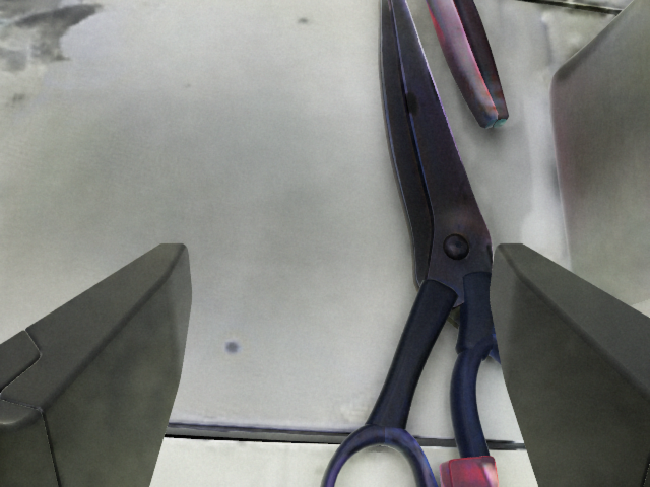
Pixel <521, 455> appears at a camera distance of 25.2cm.
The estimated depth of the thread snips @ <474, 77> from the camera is 29.0cm.
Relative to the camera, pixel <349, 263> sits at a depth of 26.6cm.
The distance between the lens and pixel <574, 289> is 10.0cm.
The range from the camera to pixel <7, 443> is 6.6cm.
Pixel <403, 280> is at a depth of 26.7cm.
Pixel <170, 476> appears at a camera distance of 22.9cm.
